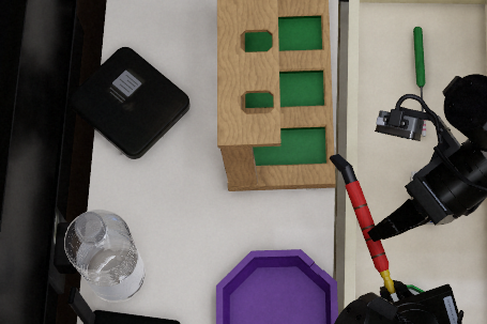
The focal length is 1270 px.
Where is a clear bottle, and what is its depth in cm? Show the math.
Location: (122, 278)
Edge pixels: (78, 270), (133, 242)
Size in the image = √((133 - 78)² + (270 - 242)²) = 62 px
Physical size ≈ 6.6 cm
Depth = focal length × physical size / size in the image = 1270 × 6.6 / 62 = 135.2 cm
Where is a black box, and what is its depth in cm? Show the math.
Location: (124, 107)
Edge pixels: (101, 134), (157, 70)
Size in the image = √((157 - 101)² + (134 - 70)²) = 85 px
Physical size ≈ 10.5 cm
Depth = focal length × physical size / size in the image = 1270 × 10.5 / 85 = 156.9 cm
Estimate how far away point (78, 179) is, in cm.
178.9
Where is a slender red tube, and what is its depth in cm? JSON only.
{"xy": [344, 166], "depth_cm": 133.0}
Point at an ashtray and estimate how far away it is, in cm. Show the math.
Location: (269, 311)
Edge pixels: (216, 310), (337, 310)
Size in the image = 337 - 216 = 121 px
Physical size ≈ 13.8 cm
Depth = focal length × physical size / size in the image = 1270 × 13.8 / 121 = 144.8 cm
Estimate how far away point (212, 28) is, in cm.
160.2
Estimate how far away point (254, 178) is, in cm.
148.7
